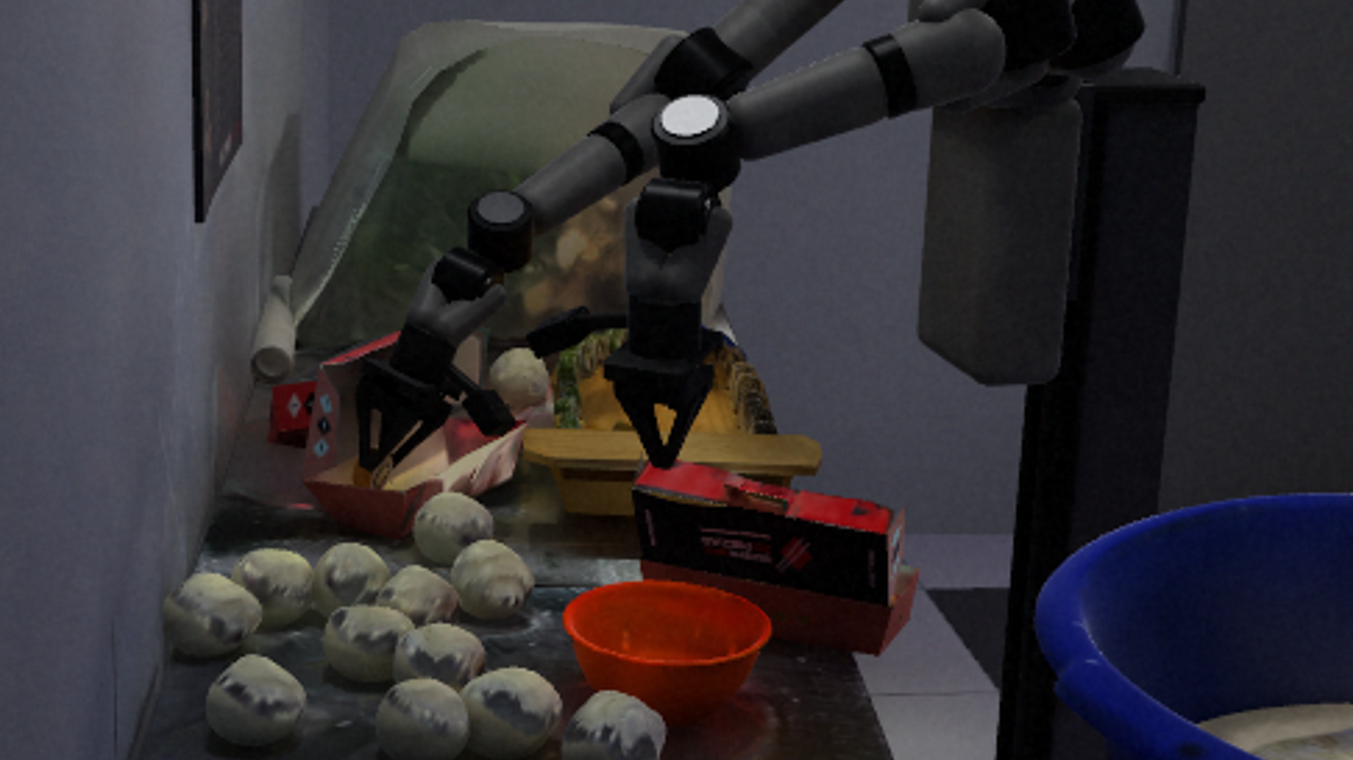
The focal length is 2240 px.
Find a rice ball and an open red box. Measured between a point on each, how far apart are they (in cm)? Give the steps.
Rice ball: at (466, 524), depth: about 202.0 cm
Open red box: at (683, 538), depth: about 186.8 cm
Offset in the image plane: about 18.1 cm
Depth offset = 202.0 - 186.8 = 15.2 cm
Straight-line distance = sqrt(offset in the image plane^2 + depth offset^2) = sqrt(18.1^2 + 15.2^2) = 23.6 cm
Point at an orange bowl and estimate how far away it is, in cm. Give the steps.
Pixel: (683, 644)
Opposite edges: (573, 599), (745, 681)
Size in the image = sqrt((745 - 573)^2 + (681 - 599)^2) = 191 px
True size: about 15.5 cm
Distance = focal length * true size / size in the image = 2240 * 15.5 / 191 = 181.8 cm
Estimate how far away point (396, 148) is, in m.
2.614
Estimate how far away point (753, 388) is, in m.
2.256
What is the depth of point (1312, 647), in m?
1.729
